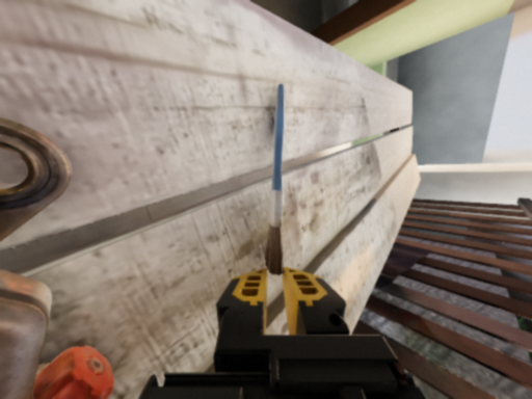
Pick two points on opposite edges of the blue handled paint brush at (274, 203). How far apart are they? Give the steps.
Physical size ≈ 15.4 cm
Opposite edges: (274, 274), (275, 106)
Size in the image = √((275 - 274)² + (274 - 106)²) = 168 px
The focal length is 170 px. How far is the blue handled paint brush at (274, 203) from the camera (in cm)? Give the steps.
Depth = focal length · physical size / size in the image = 170 · 15.4 / 168 = 15.6 cm
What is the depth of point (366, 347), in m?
0.07
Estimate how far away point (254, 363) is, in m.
0.07
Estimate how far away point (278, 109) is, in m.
0.15
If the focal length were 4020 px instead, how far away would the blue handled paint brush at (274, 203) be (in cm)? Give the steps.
Depth = focal length · physical size / size in the image = 4020 · 15.4 / 168 = 368.5 cm
